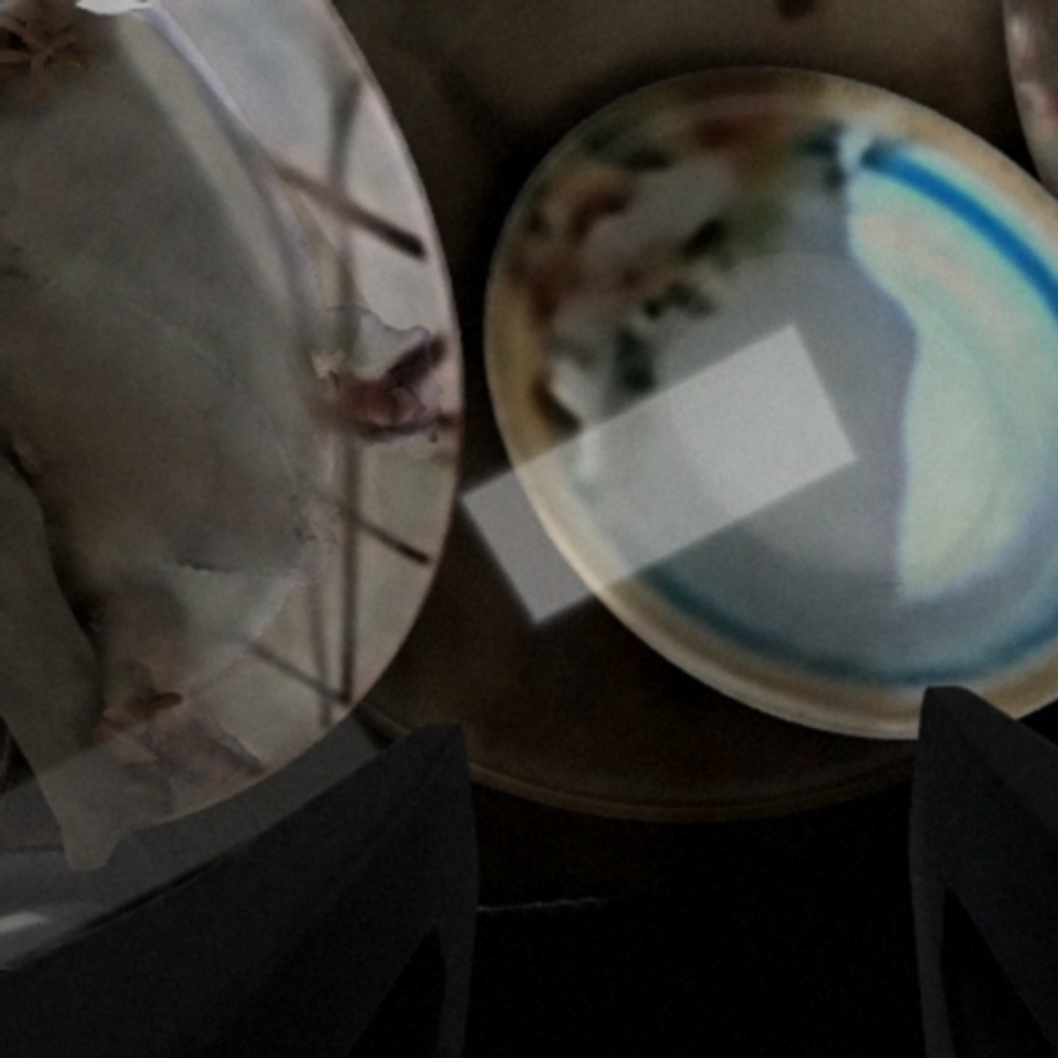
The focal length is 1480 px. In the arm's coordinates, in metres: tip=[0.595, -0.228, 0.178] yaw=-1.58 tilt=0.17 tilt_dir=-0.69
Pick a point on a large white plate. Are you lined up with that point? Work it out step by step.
Large white plate: at (359, 187)
Spot straight below the gripper: (597, 318)
Gap right in the image ~ -0.035 m
Gap up in the image ~ 0.022 m
Image right, in the arm's axes = (cos(yaw), sin(yaw)) = (cos(-1.58), sin(-1.58)) = (-0.009, -1.000)
Image up, in the arm's axes = (-sin(yaw), cos(yaw)) = (1.000, -0.009)
Move = gap right * image right + gap up * image up = -0.035 * (-0.009, -1.000) + 0.022 * (1.000, -0.009) = (0.022, 0.035) m
Target = tip + move = (0.595, -0.228) + (0.022, 0.035) = (0.617, -0.193) m
Length of the move = sqrt(0.022**2 + 0.035**2) = 0.041 m
Lined up (within 0.02 m)? 0.041 >= 0.02, so no
